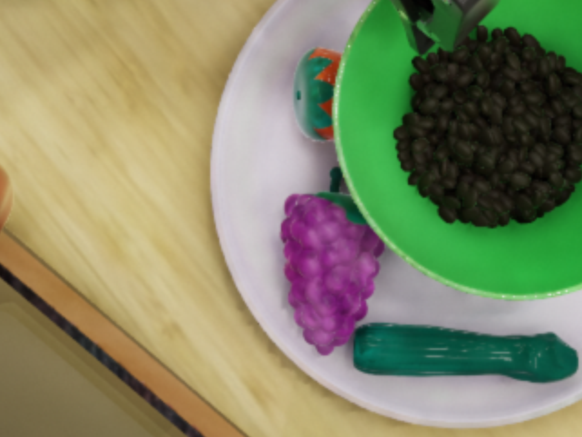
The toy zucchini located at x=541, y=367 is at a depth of 383 millimeters.
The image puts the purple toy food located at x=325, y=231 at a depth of 373 millimeters.
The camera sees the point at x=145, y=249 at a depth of 434 millimeters.
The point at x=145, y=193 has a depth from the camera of 435 millimeters.
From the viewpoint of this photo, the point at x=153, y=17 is 439 millimeters away.
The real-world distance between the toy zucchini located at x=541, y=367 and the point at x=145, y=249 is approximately 205 millimeters.
